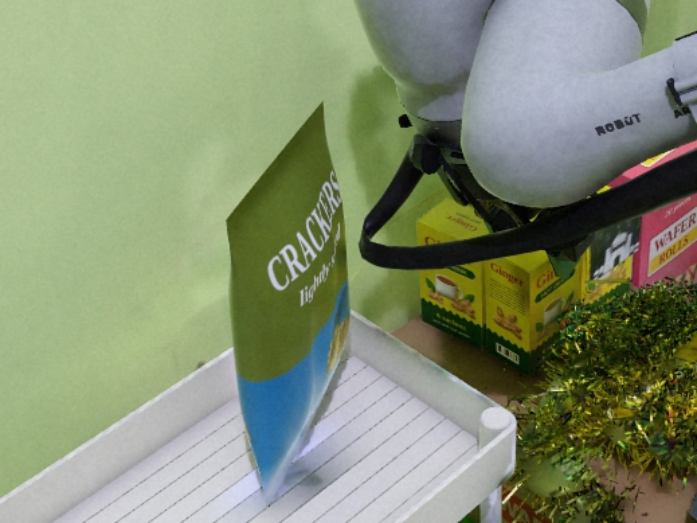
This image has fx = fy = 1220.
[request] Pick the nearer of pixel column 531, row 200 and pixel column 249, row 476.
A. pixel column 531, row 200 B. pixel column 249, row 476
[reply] A
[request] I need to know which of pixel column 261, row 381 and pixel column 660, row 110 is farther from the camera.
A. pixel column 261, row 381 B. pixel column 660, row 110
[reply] A
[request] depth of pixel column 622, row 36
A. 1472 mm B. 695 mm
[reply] B
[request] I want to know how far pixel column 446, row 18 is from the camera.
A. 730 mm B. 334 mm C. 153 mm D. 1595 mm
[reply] A
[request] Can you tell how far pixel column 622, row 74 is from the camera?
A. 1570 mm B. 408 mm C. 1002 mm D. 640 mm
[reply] D
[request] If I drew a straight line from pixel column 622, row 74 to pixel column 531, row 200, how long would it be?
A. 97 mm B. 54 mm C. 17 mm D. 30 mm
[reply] A
